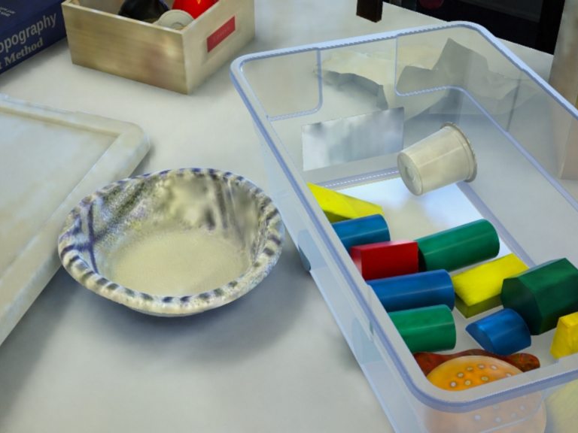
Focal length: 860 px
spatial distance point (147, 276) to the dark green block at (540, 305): 26.4 centimeters
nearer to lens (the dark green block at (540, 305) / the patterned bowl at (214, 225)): The dark green block
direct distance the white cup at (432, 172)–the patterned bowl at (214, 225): 16.7 centimeters
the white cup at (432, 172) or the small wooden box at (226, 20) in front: The white cup
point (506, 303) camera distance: 55.9 centimeters
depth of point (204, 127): 75.3 centimeters
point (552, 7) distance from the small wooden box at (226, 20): 118.3 centimeters
